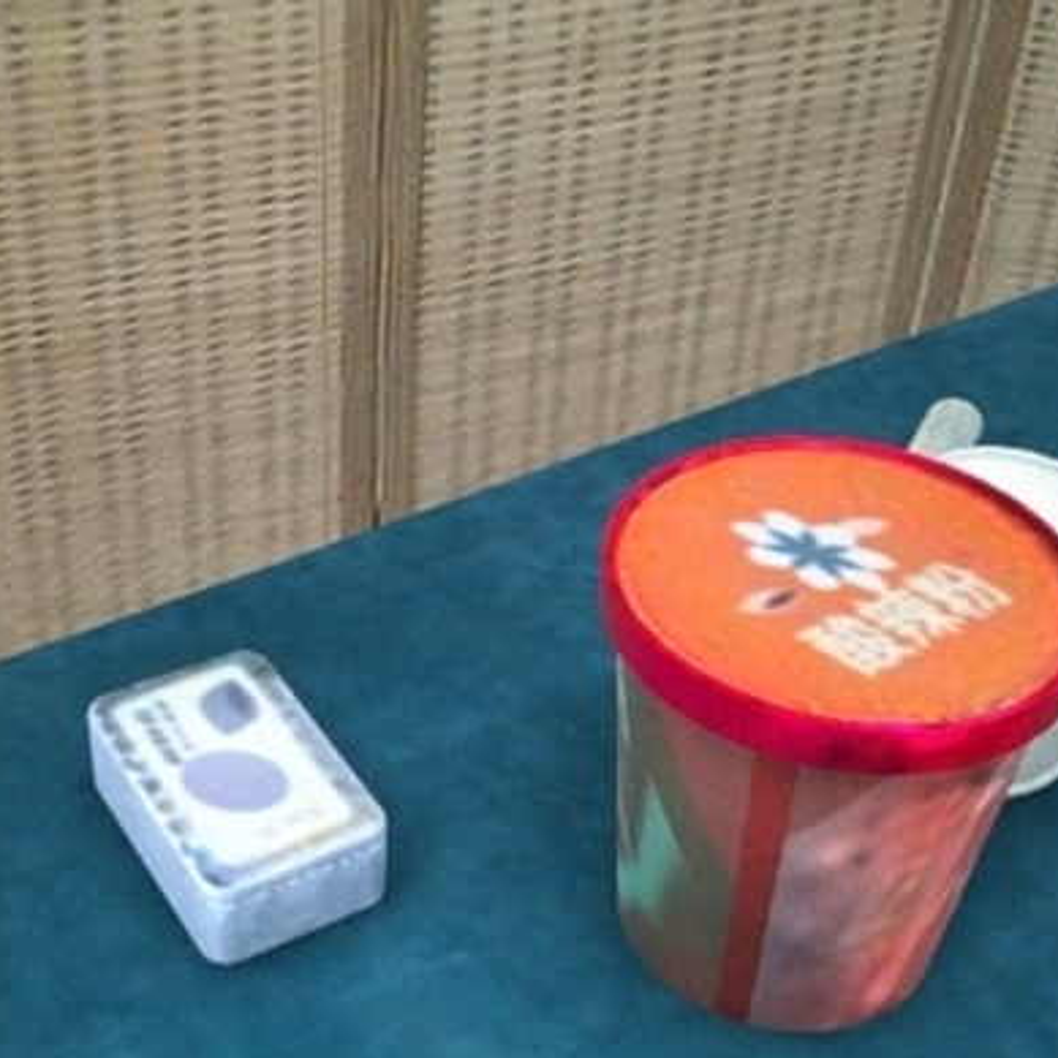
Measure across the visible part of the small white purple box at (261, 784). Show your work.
Actual span: about 6.2 cm
Endpoints: (144, 860), (329, 742)
Span in pixels = sqrt((329 - 144)^2 + (860 - 742)^2) = 219 px
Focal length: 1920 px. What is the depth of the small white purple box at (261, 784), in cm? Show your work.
Depth = focal length * actual span / span in pixels = 1920 * 6.2 / 219 = 54.4 cm
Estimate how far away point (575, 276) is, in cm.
149.3
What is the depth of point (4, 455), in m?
1.436
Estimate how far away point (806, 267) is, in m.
1.567
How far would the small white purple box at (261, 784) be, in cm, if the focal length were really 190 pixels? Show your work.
Depth = focal length * actual span / span in pixels = 190 * 6.2 / 219 = 5.4 cm
